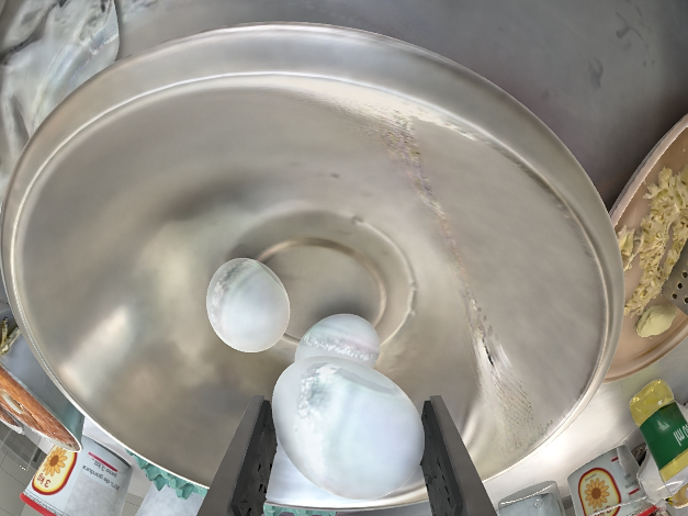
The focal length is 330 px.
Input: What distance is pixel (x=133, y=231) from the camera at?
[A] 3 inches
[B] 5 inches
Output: [B] 5 inches
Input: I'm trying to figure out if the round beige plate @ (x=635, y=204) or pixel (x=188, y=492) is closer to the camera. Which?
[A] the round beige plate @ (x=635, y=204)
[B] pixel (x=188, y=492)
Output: [A] the round beige plate @ (x=635, y=204)
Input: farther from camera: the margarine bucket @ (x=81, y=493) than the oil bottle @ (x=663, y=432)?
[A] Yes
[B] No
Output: [A] Yes
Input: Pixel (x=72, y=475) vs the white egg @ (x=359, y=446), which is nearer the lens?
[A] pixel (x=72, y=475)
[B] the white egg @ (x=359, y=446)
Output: [B] the white egg @ (x=359, y=446)
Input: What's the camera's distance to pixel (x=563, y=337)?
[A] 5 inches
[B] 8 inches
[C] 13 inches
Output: [A] 5 inches
